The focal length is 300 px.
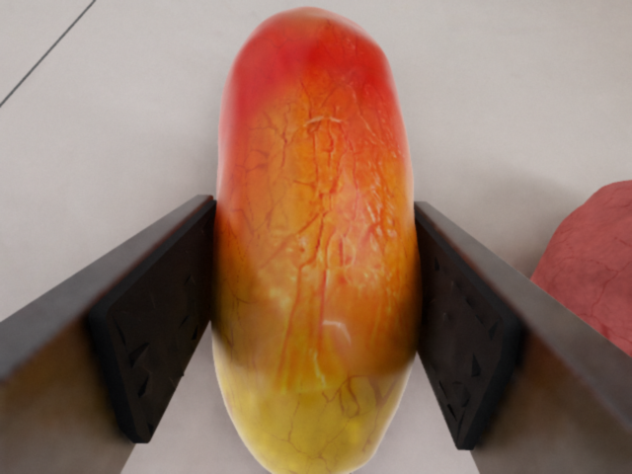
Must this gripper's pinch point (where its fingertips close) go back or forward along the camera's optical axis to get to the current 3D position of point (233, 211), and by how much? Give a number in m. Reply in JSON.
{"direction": "back", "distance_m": 0.024}

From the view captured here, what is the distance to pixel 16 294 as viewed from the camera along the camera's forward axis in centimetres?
9.6

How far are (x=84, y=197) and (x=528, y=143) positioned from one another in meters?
0.167

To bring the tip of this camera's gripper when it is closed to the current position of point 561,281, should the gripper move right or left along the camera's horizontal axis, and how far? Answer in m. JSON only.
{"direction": "right", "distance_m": 0.056}

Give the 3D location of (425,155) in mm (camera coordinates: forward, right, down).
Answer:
(113, 41, -31)

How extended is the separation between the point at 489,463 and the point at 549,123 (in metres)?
0.129

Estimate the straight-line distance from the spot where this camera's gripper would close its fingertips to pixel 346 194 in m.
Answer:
0.030

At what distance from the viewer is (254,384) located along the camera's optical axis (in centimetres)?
4.7

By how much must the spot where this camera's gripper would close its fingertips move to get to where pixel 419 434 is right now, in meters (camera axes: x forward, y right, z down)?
(0.009, 0.032, 0.056)

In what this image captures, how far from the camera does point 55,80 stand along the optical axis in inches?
4.69

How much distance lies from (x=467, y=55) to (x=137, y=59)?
0.455 ft

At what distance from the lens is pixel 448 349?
0.046 m

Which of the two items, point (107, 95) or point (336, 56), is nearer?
point (336, 56)

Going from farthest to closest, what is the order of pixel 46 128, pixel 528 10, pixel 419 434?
pixel 528 10, pixel 46 128, pixel 419 434

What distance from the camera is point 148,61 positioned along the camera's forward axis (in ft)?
0.402

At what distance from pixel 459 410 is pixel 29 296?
125 millimetres

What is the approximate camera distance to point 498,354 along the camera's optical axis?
0.114 ft

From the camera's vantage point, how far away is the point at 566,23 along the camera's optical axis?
133 mm

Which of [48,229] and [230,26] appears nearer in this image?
[48,229]

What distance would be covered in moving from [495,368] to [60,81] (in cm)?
16.9

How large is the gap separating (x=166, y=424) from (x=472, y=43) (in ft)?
0.599

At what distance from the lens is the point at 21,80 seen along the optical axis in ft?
0.389

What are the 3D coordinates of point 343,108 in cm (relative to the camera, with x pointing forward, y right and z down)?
(5.5, 0.5, -2.4)

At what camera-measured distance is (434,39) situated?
12.9cm

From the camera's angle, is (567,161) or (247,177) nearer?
(247,177)

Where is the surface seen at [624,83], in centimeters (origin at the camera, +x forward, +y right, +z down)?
(12.4, 12.9, -6.4)

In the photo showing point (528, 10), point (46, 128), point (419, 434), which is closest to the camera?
point (419, 434)
